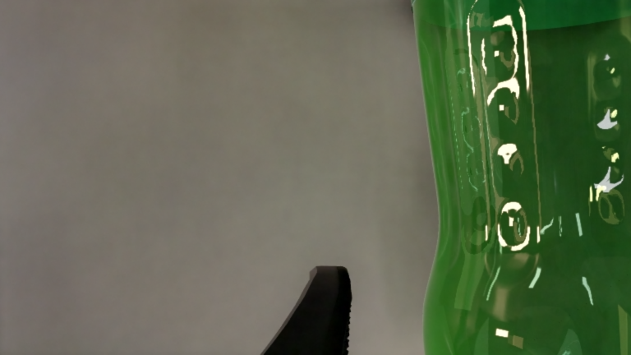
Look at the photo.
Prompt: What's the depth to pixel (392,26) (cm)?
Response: 17.3 cm

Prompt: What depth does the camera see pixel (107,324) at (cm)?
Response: 16.9 cm

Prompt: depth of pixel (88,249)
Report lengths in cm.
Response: 16.8 cm

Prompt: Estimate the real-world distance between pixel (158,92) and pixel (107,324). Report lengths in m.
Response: 0.060 m

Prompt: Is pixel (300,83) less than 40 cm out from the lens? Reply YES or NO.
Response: YES

